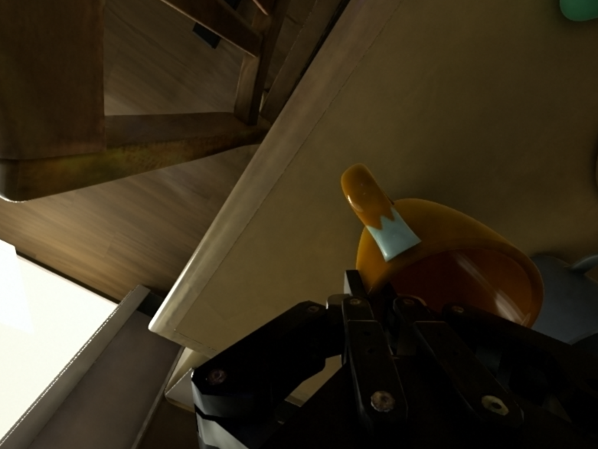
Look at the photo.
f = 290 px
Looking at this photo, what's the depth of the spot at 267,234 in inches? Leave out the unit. 10.0
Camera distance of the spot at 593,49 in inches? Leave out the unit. 7.5
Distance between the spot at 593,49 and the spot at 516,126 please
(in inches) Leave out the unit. 2.2
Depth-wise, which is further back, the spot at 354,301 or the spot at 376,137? spot at 376,137
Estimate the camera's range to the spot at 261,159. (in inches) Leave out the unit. 9.1
